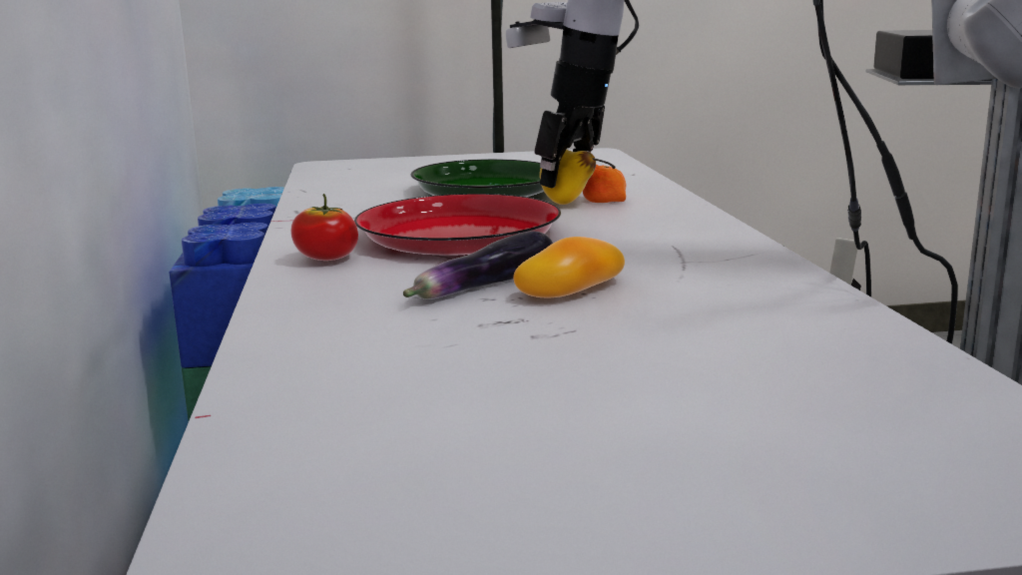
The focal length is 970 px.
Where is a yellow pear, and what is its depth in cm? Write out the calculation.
Location: (566, 182)
Endpoints: (546, 194), (593, 156)
Apparent span = sqrt((593 - 546)^2 + (194 - 156)^2) = 60 px
Physical span ≈ 8.4 cm
Distance = focal length * physical span / apparent span = 970 * 8.4 / 60 = 135.8 cm
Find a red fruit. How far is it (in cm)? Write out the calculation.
Location: (333, 239)
Endpoints: (302, 211), (346, 255)
Apparent span = sqrt((346 - 302)^2 + (255 - 211)^2) = 62 px
Physical span ≈ 6.8 cm
Distance = focal length * physical span / apparent span = 970 * 6.8 / 62 = 106.4 cm
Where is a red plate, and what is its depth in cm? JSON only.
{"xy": [417, 221], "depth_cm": 125.4}
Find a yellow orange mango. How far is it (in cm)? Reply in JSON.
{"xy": [548, 269], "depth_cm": 91.1}
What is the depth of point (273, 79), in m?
2.099
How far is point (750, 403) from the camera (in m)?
0.684
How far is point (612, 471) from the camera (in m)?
0.592
